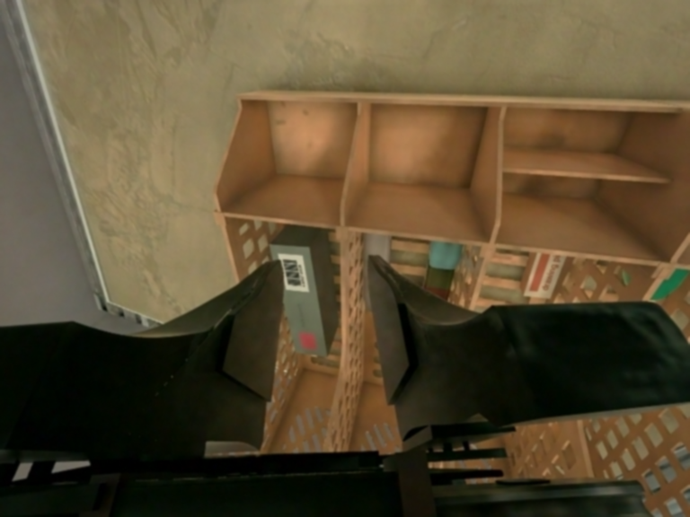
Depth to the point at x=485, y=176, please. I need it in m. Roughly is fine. 0.19 m.
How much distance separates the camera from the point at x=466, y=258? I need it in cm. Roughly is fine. 22 cm.
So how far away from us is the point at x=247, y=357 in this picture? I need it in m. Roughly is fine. 0.10 m.
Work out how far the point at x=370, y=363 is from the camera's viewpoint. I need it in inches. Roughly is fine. 15 in.
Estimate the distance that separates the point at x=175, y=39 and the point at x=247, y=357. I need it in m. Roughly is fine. 0.25 m.
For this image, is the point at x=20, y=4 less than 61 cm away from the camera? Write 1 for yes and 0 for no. 1
